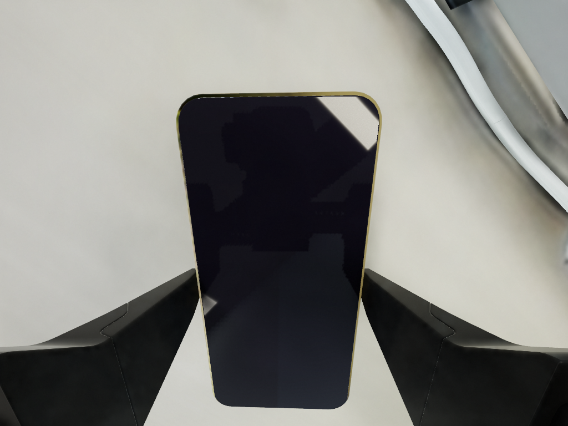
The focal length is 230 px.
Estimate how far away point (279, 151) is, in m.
0.09
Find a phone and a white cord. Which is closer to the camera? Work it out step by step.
Phone: pixel (257, 190), depth ≈ 8.9 cm
White cord: pixel (527, 158), depth ≈ 14.3 cm
Depths: 8.9 < 14.3
Closer: phone
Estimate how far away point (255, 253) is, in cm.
9.8
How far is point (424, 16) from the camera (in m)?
0.12
